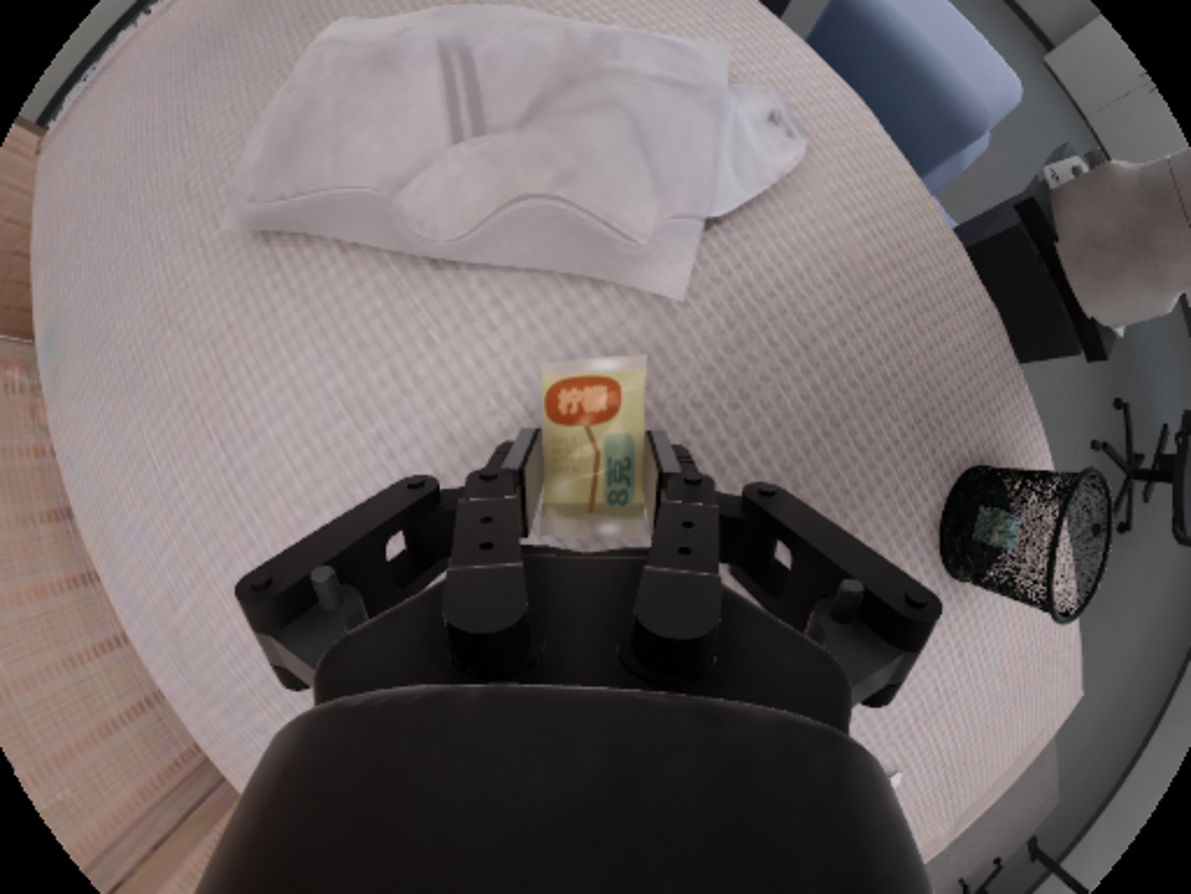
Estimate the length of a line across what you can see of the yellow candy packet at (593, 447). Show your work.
Actual size ≈ 6.4 cm
Opposite edges: (593, 358), (593, 537)
Size in pixels = 537 - 358 = 179 px
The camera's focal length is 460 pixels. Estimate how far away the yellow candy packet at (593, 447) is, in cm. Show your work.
Depth = focal length * actual size / size in pixels = 460 * 6.4 / 179 = 16.4 cm
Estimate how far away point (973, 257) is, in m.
0.32
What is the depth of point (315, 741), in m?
0.02
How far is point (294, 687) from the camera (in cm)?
7.0
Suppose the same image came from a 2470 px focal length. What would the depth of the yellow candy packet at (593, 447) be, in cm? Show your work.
Depth = focal length * actual size / size in pixels = 2470 * 6.4 / 179 = 88.3 cm
